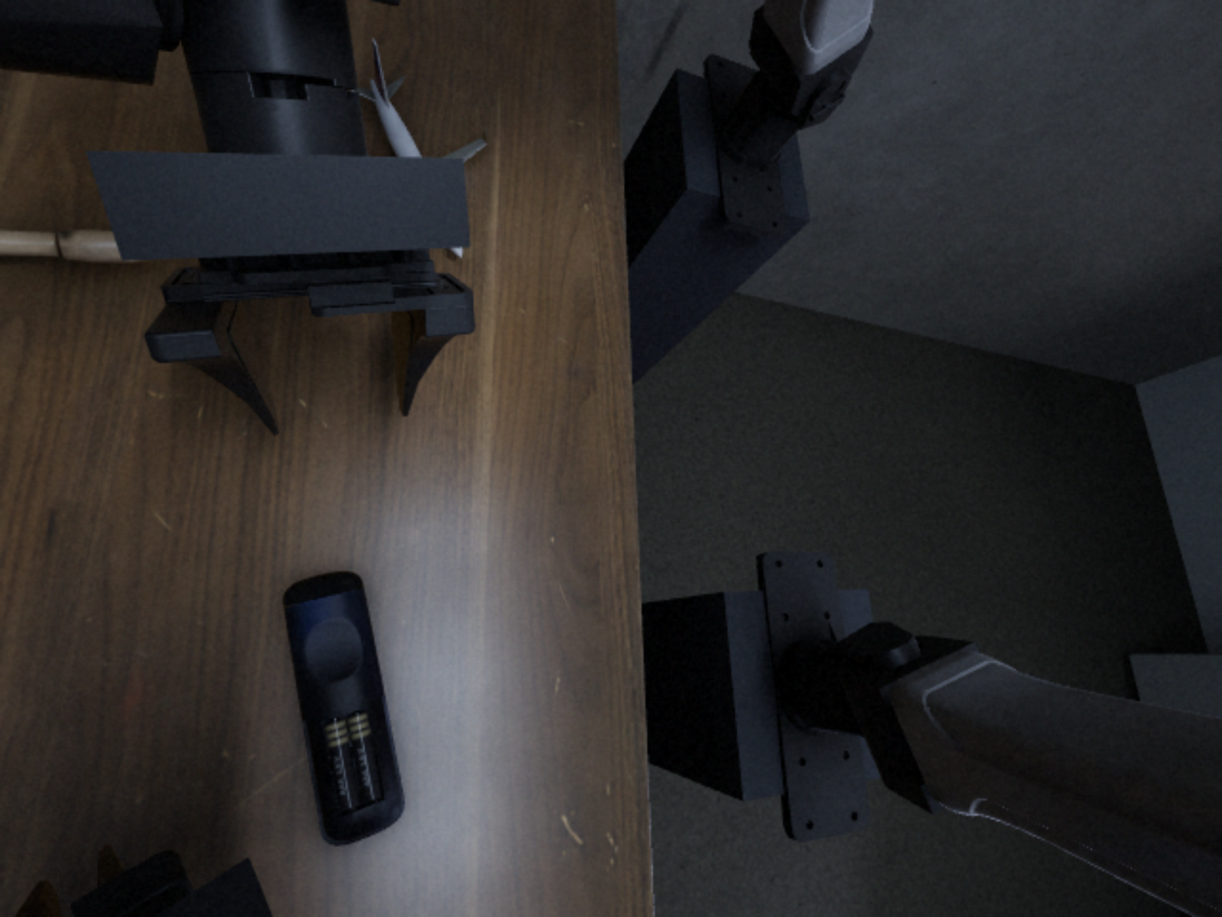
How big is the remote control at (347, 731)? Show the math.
Physical size ≈ 13.7 cm
Opposite edges: (320, 575), (366, 837)
Apparent size = √((366 − 320)² + (837 − 575)²) = 266 px
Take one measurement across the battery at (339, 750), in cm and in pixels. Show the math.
Physical size ≈ 4.5 cm
Opposite edges: (334, 718), (349, 807)
Apparent size = √((349 − 334)² + (807 − 718)²) = 90 px
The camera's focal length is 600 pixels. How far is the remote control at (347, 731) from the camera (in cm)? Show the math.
Depth = focal length × physical size / apparent size = 600 × 13.7 / 266 = 30.9 cm
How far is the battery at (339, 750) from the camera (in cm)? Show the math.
Depth = focal length × physical size / apparent size = 600 × 4.5 / 90 = 30.0 cm
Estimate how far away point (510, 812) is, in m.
0.353
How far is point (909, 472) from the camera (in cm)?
178.9
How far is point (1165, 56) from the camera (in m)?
1.052
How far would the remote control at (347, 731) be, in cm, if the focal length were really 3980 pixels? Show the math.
Depth = focal length × physical size / apparent size = 3980 × 13.7 / 266 = 205.0 cm
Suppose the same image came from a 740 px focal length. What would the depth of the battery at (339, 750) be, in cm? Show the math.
Depth = focal length × physical size / apparent size = 740 × 4.5 / 90 = 37.0 cm
